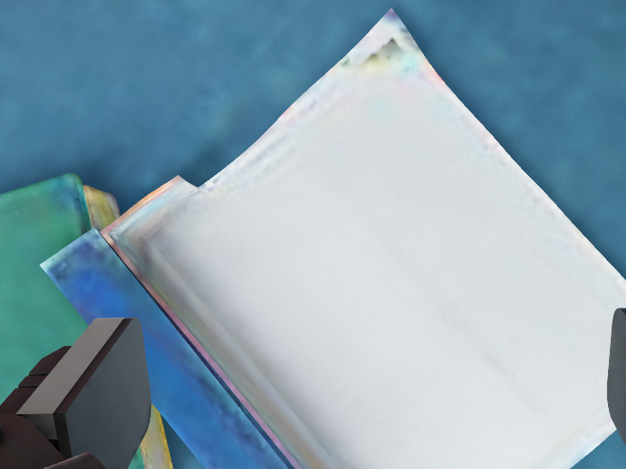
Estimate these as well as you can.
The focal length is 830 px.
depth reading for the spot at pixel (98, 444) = 13 cm.
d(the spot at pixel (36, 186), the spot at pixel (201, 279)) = 6 cm.
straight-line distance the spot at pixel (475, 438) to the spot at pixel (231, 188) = 12 cm.
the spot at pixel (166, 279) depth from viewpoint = 28 cm.
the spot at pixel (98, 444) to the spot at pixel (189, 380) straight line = 13 cm.
